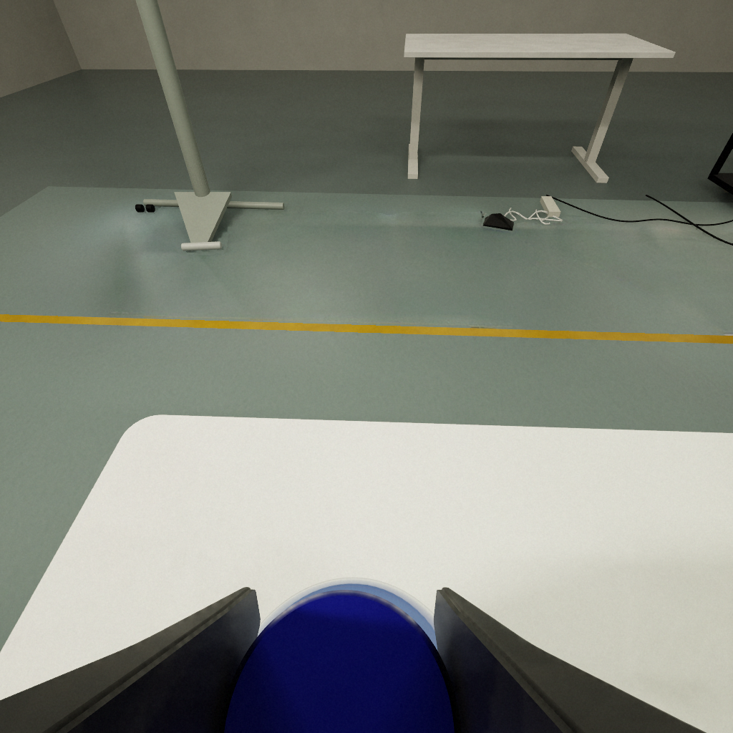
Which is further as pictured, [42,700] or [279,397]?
[279,397]

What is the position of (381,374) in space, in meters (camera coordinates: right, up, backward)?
(0.056, -0.031, -1.558)

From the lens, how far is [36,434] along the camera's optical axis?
4.524 feet

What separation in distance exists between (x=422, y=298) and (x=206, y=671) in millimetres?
1891

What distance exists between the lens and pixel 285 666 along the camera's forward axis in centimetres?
7.3

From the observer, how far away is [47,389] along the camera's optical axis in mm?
1523

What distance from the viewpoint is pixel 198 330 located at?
5.754ft

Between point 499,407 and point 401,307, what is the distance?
661mm

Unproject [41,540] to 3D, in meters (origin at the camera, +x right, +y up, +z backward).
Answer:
(-0.894, -0.479, -1.126)

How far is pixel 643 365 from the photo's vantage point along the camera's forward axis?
1580mm

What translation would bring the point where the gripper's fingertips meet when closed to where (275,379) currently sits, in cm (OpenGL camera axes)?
(-33.9, 0.4, -145.2)

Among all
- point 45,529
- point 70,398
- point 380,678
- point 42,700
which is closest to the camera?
point 42,700

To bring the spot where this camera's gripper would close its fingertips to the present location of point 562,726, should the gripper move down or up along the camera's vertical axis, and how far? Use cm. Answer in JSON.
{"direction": "up", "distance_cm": 2.1}

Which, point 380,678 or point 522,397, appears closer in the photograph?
point 380,678

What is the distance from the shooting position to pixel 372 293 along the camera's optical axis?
6.332ft

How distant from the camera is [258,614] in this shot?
0.09m

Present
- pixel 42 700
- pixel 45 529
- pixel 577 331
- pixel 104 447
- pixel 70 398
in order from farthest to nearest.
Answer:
pixel 577 331, pixel 70 398, pixel 104 447, pixel 45 529, pixel 42 700

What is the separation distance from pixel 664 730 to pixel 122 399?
1.71m

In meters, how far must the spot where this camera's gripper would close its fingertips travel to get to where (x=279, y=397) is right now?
1.43

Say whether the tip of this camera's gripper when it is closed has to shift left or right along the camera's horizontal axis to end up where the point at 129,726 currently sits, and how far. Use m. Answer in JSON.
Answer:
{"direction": "left", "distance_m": 0.020}

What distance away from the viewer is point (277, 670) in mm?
73

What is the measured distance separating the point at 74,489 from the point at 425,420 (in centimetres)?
111.2

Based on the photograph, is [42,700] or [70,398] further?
[70,398]

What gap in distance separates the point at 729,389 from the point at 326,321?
155.3 centimetres

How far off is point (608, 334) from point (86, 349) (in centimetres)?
215.3

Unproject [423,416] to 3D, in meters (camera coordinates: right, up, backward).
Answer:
(0.197, -0.174, -1.415)

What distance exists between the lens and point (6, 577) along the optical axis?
106.1 cm
